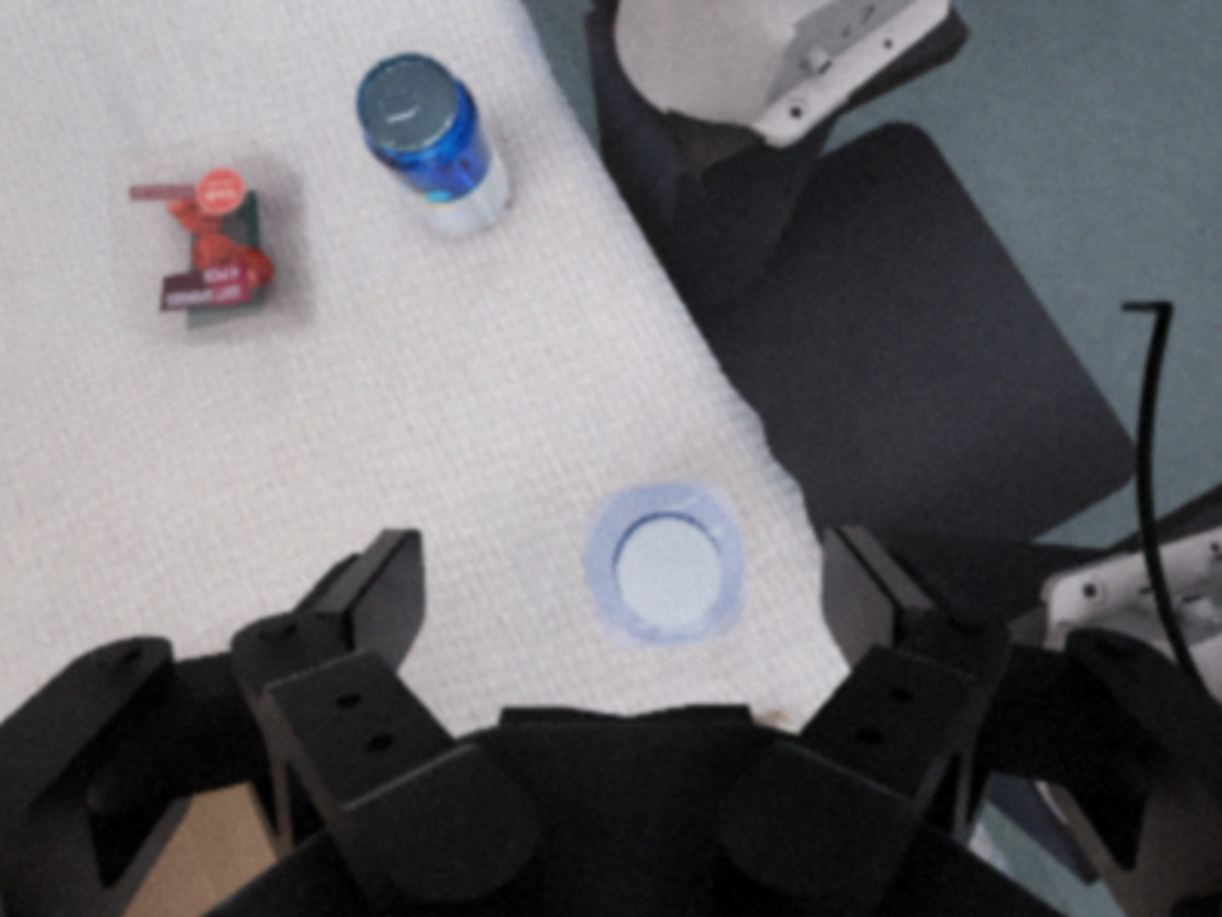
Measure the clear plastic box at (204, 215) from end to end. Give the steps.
True span ≈ 12.6 cm
Edges: (198, 135), (216, 341)
Apparent span = √((216 - 198)² + (341 - 135)²) = 207 px
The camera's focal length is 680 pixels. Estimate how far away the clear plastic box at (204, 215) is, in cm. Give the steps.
Depth = focal length × true span / apparent span = 680 × 12.6 / 207 = 41.4 cm
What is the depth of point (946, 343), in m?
1.024
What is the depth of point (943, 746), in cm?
6.9
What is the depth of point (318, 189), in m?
0.464
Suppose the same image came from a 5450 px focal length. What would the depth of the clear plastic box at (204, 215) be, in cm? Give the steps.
Depth = focal length × true span / apparent span = 5450 × 12.6 / 207 = 331.7 cm
